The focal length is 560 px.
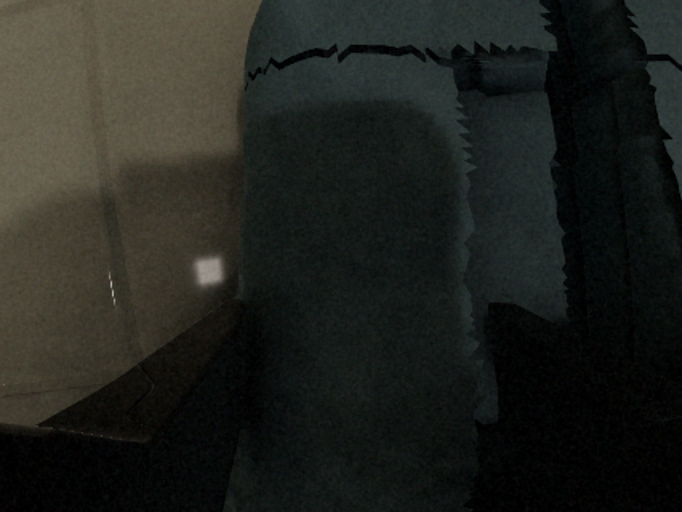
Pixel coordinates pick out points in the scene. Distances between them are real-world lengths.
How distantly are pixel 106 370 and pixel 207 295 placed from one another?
0.116ft

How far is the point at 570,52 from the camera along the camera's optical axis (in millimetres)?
116

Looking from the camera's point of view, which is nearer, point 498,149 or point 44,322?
point 498,149

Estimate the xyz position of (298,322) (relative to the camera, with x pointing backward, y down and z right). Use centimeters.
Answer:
(-9.1, 1.1, -0.7)

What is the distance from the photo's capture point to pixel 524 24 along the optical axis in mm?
92

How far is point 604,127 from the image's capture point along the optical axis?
10.7 centimetres

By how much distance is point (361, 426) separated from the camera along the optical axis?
0.281 ft

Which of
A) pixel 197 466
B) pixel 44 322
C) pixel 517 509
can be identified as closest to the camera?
pixel 197 466

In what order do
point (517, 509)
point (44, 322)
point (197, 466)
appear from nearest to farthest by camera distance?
1. point (197, 466)
2. point (517, 509)
3. point (44, 322)

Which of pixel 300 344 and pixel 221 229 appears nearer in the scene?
pixel 300 344

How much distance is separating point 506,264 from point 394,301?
0.03 metres

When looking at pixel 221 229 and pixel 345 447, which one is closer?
pixel 345 447

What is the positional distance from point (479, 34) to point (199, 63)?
0.09 meters

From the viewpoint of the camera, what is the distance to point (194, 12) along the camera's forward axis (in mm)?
147

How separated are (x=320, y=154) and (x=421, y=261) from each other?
0.080ft

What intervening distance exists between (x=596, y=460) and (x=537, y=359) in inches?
0.82

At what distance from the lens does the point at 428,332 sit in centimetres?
8.7

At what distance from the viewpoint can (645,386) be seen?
6.8 centimetres

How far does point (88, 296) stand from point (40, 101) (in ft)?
0.19

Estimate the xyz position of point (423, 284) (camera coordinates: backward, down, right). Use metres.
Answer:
(-0.089, 0.004, 0.013)

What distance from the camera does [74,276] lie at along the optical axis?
0.14 meters

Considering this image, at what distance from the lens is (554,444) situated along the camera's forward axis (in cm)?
7.9

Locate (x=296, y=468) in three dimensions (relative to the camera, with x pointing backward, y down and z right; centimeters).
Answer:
(-8.8, 3.5, -0.7)
